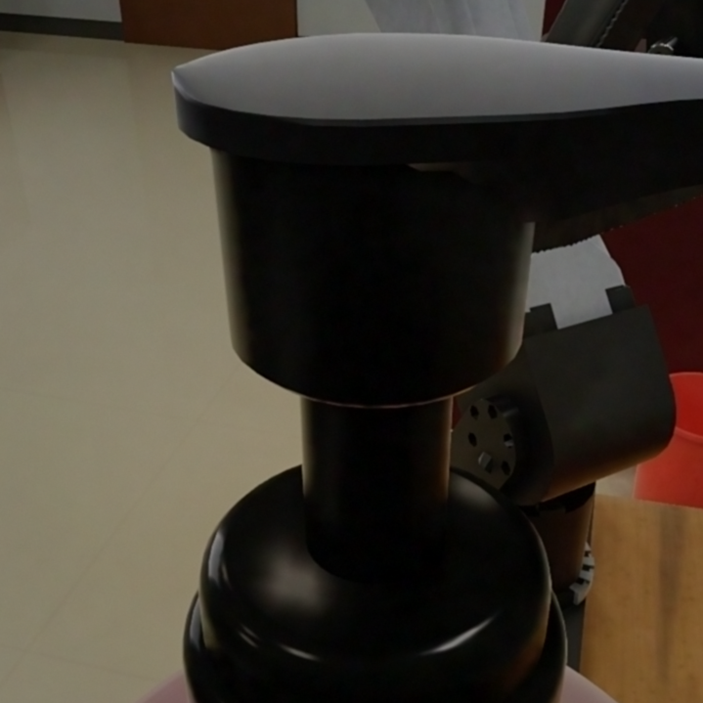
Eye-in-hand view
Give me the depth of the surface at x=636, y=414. 14.5 inches
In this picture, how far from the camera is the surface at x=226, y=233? 1.8 inches
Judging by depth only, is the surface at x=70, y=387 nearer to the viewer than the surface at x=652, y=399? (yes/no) No
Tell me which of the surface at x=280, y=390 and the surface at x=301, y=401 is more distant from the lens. The surface at x=280, y=390
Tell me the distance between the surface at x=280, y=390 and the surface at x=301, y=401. 73.8 inches
